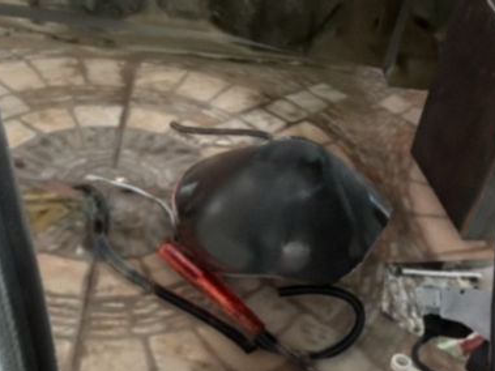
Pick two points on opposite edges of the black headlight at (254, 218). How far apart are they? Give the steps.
True size ≈ 17.3 cm
Edges: (211, 270), (318, 143)
Size in the image = √((318 − 211)² + (270 − 143)²) = 166 px
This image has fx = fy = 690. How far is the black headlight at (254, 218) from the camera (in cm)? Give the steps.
Distance from the camera = focal length × true size ÷ size in the image = 690 × 17.3 ÷ 166 = 71.9 cm
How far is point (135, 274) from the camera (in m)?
0.740
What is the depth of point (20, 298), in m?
0.359
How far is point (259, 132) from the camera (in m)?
0.939
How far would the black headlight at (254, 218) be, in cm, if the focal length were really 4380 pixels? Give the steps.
Distance from the camera = focal length × true size ÷ size in the image = 4380 × 17.3 ÷ 166 = 456.5 cm
